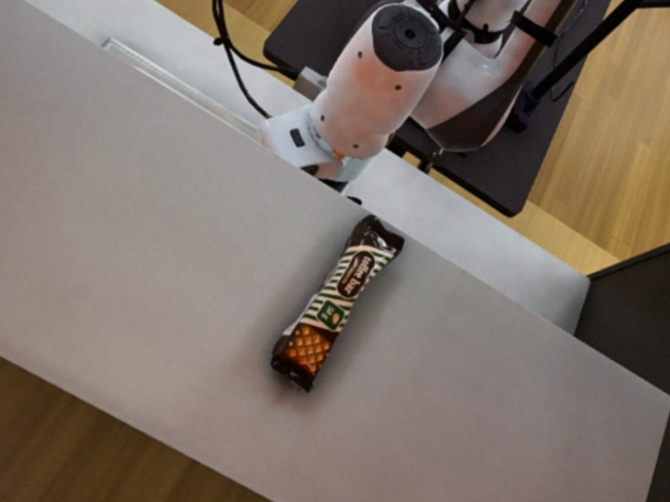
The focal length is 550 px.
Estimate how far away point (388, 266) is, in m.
0.410
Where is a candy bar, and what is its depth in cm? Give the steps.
Position in the image: (296, 341)
Edge pixels: (287, 376), (383, 226)
Size in pixels = √((383 - 287)² + (376 - 226)²) = 178 px
Real size ≈ 12.5 cm
Distance from the camera = focal length × real size / size in pixels = 550 × 12.5 / 178 = 38.6 cm
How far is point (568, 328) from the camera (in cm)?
105.8
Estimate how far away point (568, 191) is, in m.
2.304
